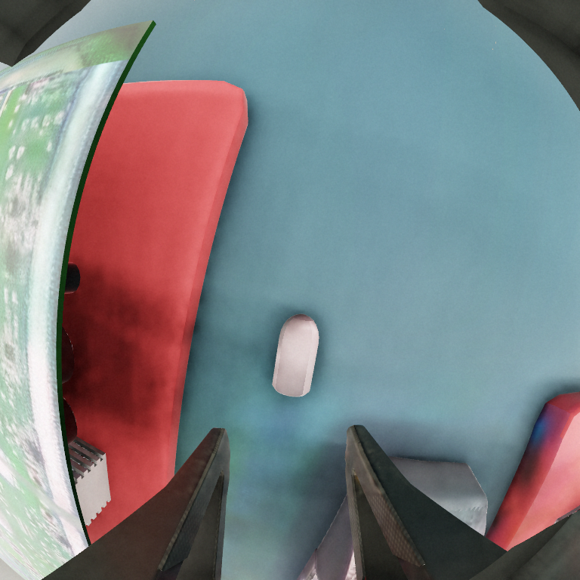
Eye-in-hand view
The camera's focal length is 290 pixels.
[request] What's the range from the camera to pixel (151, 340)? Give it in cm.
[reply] Around 11.8 cm.
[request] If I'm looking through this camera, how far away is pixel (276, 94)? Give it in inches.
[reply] Pixel (276, 94) sits about 4.8 in away.
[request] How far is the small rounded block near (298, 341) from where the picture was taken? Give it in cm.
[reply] 11.4 cm.
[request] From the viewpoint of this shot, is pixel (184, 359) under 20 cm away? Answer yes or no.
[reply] yes
